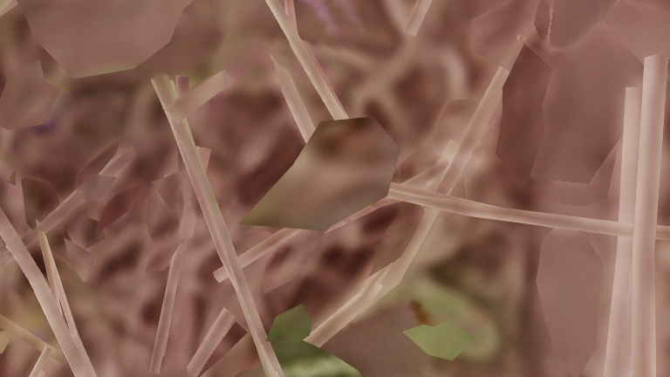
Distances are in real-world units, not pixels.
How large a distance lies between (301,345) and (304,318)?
1.2cm

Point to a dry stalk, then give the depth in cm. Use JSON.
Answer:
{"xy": [18, 250], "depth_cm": 16.2}

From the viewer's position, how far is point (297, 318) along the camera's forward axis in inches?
6.14

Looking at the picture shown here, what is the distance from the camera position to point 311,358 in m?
0.166

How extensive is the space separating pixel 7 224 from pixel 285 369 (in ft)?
0.266

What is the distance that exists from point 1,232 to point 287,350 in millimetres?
79

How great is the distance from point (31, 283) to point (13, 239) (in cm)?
1.2

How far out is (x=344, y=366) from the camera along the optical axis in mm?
165

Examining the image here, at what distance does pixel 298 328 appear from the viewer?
158mm

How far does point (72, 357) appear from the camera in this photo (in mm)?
167

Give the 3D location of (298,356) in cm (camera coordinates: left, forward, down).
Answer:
(1.0, 16.6, 4.4)

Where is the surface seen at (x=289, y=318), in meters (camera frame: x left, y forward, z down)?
(0.011, 0.156, 0.032)

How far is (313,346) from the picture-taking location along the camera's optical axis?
164 millimetres

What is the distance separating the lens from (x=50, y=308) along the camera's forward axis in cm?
16.5

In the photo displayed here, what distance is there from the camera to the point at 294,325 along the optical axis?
0.516 ft
